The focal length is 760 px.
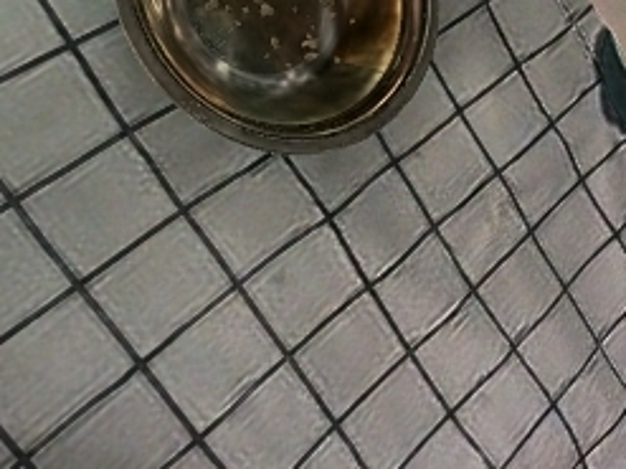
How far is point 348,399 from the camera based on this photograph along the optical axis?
0.346 m

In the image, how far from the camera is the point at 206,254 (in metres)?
0.319

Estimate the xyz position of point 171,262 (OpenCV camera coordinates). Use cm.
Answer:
(-5.5, 1.0, 31.3)

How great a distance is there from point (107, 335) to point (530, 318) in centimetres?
20.5

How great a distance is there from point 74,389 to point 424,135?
7.20 inches

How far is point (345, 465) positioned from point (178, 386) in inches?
3.29

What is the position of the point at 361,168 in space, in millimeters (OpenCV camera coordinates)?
(22, -30, 347)

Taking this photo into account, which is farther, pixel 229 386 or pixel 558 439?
pixel 558 439

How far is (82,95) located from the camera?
29.5 centimetres

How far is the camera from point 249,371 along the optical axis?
326 millimetres

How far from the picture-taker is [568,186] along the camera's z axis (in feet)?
1.314

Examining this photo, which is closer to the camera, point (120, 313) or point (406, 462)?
point (120, 313)

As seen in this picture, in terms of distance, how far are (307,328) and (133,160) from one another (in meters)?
0.102

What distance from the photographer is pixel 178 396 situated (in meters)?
0.313

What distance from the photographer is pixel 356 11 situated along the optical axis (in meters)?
0.327

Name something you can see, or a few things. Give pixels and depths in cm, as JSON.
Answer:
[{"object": "metal bowl", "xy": [368, 39], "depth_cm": 32.2}]

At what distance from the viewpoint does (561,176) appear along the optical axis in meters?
0.397
